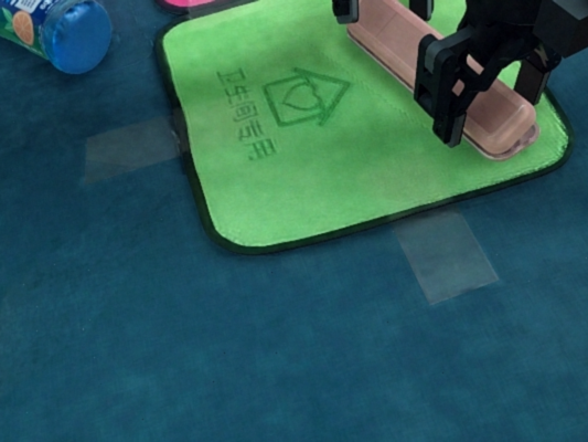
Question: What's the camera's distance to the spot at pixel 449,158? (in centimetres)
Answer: 51.6 cm

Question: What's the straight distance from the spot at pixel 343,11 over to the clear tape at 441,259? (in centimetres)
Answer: 22.0 cm

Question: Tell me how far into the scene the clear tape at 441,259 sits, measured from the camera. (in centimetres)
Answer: 47.2 cm

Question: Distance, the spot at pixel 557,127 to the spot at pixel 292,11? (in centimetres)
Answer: 27.0 cm

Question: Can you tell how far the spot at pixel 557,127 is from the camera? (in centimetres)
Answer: 52.2 cm

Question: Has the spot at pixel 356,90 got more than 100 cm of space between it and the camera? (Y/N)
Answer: N

